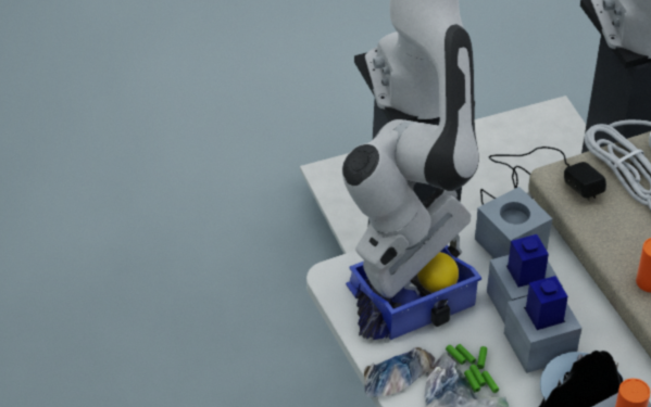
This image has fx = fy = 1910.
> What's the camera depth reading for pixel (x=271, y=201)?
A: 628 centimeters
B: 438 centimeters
B
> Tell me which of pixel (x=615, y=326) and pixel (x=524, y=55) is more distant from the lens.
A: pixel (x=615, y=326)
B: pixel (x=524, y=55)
B
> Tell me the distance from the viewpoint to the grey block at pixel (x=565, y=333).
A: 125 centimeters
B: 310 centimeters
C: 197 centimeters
B
